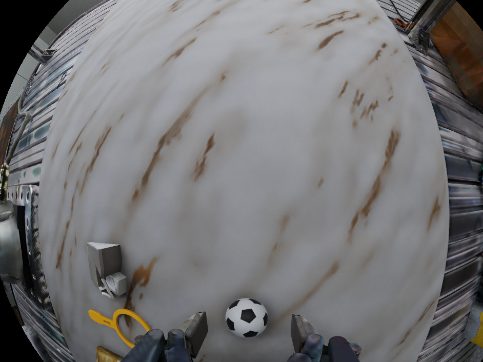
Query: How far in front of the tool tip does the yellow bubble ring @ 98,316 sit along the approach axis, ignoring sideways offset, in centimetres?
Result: 1.3
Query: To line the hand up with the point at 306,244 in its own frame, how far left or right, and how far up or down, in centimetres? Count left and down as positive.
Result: (-4.7, -5.8)
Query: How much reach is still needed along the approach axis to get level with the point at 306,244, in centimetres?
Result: 2.0
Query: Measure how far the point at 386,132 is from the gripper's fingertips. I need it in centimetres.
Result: 21.8
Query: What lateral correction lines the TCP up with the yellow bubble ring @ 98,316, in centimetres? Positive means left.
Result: +19.4
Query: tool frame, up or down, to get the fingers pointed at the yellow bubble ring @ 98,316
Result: down
